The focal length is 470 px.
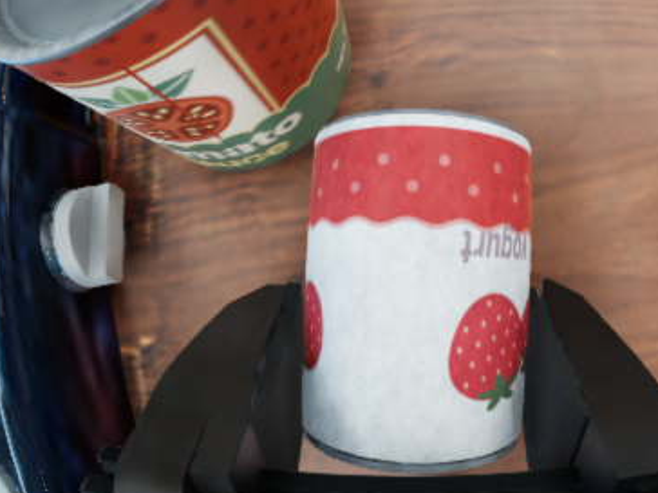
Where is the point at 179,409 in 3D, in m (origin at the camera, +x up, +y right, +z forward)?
(-0.023, -0.022, 0.064)

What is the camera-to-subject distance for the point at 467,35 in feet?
0.415

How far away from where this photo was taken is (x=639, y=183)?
115mm

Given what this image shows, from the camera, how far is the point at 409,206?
72 millimetres

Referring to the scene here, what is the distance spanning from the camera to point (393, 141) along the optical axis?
0.240ft

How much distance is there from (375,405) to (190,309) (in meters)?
0.081

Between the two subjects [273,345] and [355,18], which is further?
[355,18]

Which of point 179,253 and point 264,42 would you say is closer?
point 264,42

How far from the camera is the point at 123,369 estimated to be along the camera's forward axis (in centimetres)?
13.9

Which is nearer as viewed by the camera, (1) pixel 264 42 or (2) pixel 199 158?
(1) pixel 264 42

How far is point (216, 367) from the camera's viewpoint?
71 millimetres

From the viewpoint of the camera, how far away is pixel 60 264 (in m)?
0.113

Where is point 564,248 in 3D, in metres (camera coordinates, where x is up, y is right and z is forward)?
(-0.001, 0.065, 0.118)

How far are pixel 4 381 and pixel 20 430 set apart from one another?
13mm

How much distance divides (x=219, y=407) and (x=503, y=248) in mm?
51

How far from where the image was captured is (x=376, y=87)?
5.12 inches

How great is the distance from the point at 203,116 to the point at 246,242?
5.1 centimetres

